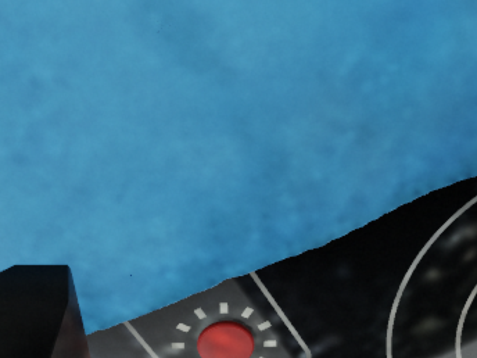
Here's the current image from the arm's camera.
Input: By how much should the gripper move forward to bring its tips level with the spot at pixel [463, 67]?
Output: 0.073m
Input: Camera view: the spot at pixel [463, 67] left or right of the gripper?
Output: right
